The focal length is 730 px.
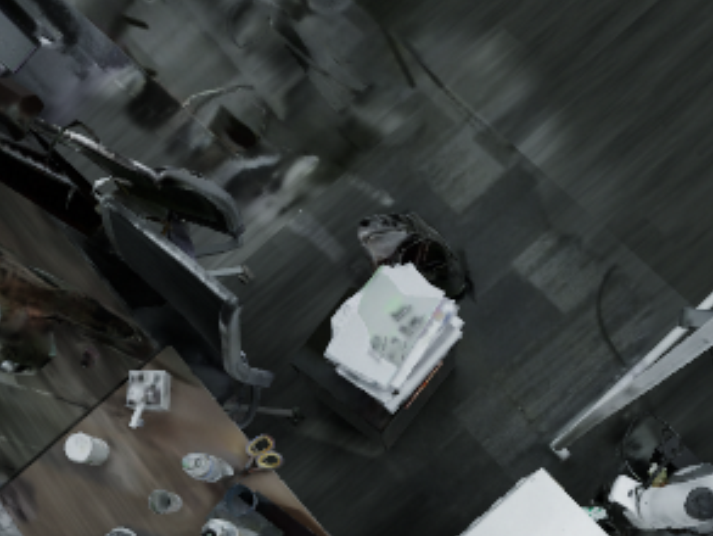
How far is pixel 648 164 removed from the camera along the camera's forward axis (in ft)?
9.170

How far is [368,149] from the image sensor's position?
2.921m

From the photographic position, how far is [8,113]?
6.597 feet

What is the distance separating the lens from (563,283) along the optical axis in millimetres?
2665

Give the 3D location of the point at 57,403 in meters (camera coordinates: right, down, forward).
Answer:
(-0.810, 0.365, 1.868)

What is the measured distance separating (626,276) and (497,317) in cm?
45.3

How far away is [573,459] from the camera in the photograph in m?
2.446

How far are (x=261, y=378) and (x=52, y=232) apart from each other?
73.1cm

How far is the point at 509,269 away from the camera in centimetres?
270.2

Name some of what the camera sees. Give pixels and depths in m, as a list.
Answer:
- sheet (400,327): 1.944 m

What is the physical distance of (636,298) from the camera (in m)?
2.625

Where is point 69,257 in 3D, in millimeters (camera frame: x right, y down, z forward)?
(-814, -26, 2018)

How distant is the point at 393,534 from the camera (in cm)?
240.0
